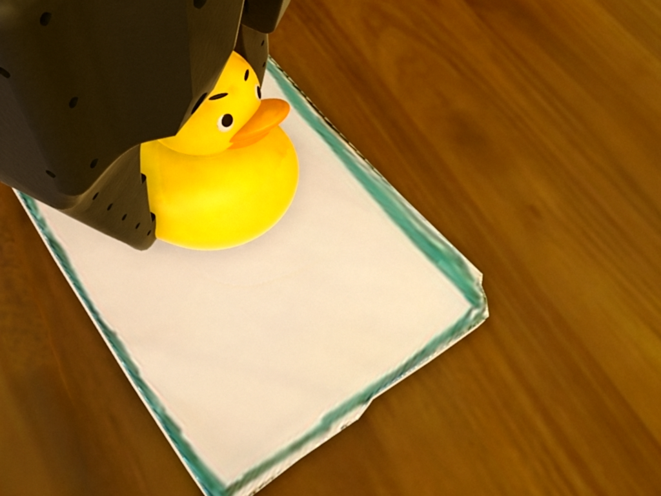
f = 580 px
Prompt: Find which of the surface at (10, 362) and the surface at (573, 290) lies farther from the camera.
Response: The surface at (573, 290)

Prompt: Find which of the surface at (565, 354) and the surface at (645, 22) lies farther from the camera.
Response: The surface at (645, 22)

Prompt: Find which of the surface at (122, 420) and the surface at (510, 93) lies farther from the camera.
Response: The surface at (510, 93)

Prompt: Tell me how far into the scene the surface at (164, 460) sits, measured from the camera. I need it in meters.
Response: 0.157 m

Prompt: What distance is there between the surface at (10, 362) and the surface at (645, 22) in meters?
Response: 0.288 m

